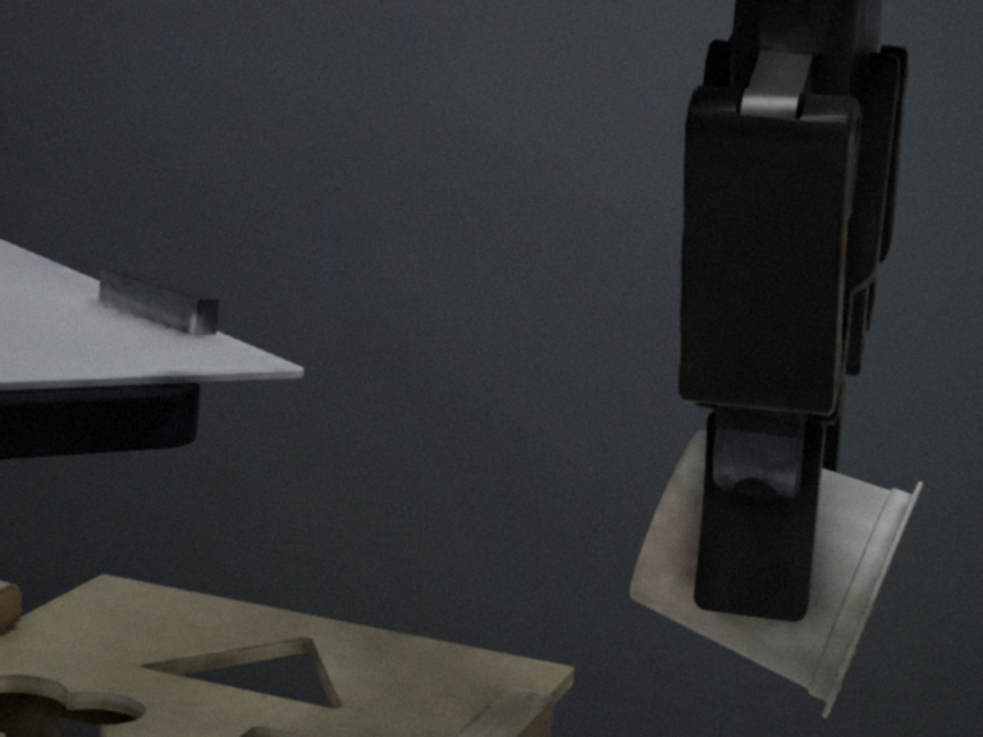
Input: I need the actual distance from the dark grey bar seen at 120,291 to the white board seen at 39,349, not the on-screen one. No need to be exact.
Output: around 8 centimeters
